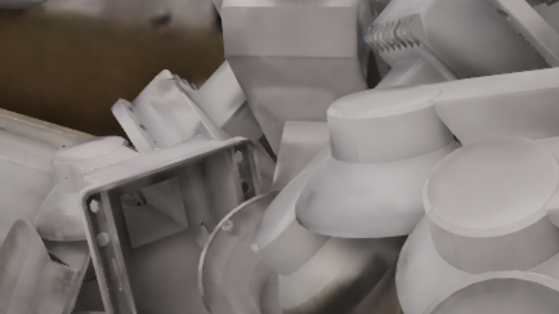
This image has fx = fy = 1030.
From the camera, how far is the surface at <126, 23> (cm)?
70.5 cm.
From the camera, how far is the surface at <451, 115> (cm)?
39.5 cm.
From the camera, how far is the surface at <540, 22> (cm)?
43.8 cm.
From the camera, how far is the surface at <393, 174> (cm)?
38.8 cm.
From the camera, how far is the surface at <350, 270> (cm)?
43.7 cm.
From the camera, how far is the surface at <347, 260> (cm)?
43.9 cm.
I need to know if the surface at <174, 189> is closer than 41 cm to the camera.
No.
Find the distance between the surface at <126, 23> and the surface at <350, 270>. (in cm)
33.0 cm.
